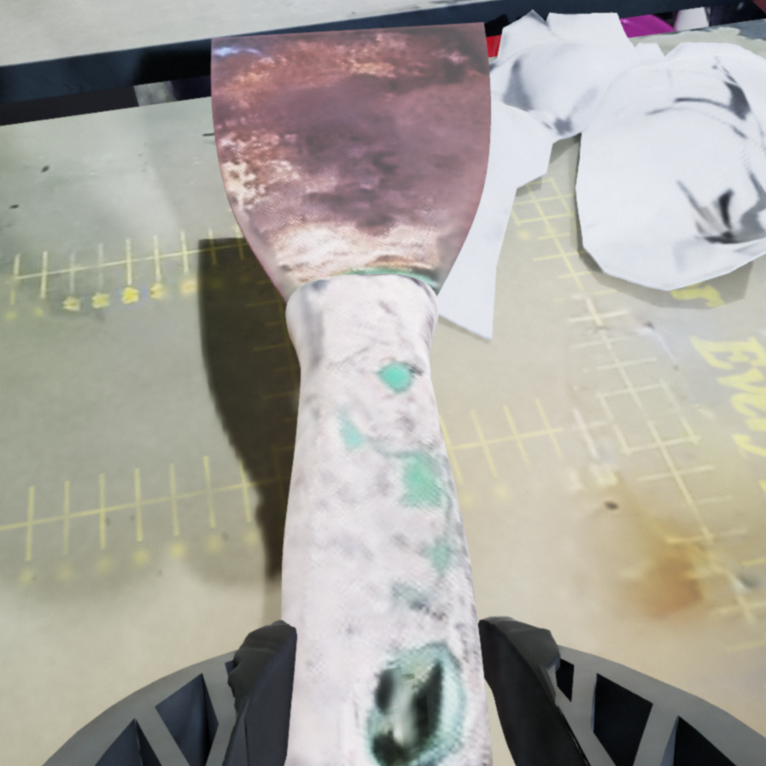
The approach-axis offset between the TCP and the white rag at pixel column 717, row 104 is 18.0cm.
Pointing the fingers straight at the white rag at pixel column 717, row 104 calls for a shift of 12.7cm right and 12.4cm up.
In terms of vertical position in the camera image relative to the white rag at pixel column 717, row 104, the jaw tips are further down.
